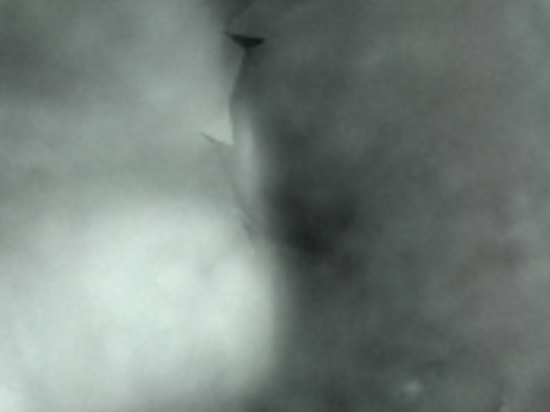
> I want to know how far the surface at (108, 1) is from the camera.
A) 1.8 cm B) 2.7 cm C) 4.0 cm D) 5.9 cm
D
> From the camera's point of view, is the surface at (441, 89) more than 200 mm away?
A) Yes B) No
B
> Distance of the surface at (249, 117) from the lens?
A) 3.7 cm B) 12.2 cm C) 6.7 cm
C
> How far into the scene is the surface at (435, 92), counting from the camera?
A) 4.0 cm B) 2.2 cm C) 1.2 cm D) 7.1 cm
D
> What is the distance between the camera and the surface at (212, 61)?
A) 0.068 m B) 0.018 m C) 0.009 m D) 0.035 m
A
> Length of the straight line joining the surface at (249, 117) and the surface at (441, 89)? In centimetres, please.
1.5 cm
